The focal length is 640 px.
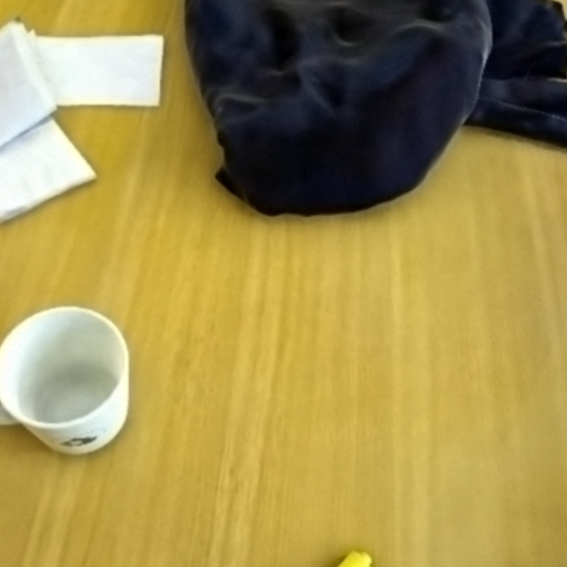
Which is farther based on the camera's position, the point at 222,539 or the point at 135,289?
the point at 135,289

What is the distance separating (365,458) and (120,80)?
19.50 inches

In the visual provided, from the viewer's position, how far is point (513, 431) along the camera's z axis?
0.550m

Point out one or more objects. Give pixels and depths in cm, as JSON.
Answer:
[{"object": "white mug", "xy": [74, 374], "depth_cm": 52.4}, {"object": "dark blue jacket", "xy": [302, 81], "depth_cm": 65.7}, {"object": "white paper", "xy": [20, 162], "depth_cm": 64.5}]

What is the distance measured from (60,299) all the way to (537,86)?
1.874 feet

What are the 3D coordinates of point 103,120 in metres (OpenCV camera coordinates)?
(-0.199, -0.180, 0.700)

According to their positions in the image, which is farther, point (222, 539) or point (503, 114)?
point (503, 114)

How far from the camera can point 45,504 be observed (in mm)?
473

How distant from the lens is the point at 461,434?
54.3 centimetres

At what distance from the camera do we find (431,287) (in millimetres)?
620

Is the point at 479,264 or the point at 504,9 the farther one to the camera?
the point at 504,9

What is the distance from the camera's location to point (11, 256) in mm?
591

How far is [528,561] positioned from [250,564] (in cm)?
20.6

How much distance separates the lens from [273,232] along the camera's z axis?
638 mm

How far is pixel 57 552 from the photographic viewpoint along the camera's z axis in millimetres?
455

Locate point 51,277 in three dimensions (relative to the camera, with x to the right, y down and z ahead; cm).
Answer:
(-21.7, -0.5, 58.3)

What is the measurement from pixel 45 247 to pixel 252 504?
0.310 metres

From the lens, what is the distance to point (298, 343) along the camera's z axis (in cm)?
57.3
